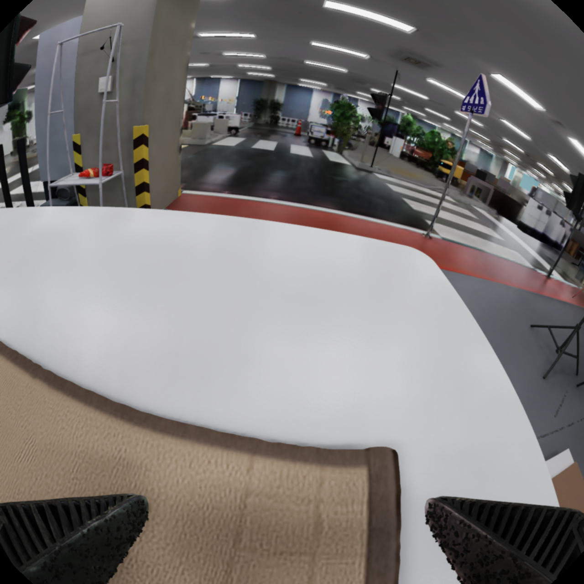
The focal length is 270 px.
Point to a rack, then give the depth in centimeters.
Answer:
(100, 178), 131.4 centimeters

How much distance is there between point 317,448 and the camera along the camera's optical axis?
12.4 centimetres

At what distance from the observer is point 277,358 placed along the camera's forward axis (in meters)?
0.184

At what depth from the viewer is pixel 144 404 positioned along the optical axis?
13.5 centimetres

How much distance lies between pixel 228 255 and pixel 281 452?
0.667 ft

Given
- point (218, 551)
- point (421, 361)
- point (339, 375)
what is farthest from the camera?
point (421, 361)

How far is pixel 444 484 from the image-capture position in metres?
0.119

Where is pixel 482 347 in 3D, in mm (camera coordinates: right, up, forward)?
(199, -58, 228)

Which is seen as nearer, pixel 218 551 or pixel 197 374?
pixel 218 551

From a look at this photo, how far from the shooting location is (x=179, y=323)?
19.1 centimetres

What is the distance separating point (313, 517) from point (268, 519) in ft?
0.070

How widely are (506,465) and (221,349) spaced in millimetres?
236

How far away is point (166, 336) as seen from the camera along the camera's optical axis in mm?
178

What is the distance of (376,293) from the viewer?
0.267 meters

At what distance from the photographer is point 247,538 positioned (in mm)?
83

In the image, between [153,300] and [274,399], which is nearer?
[274,399]

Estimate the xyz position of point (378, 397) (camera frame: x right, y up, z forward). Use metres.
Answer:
(0.060, -0.073, 0.170)

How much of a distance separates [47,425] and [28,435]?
0.053 feet
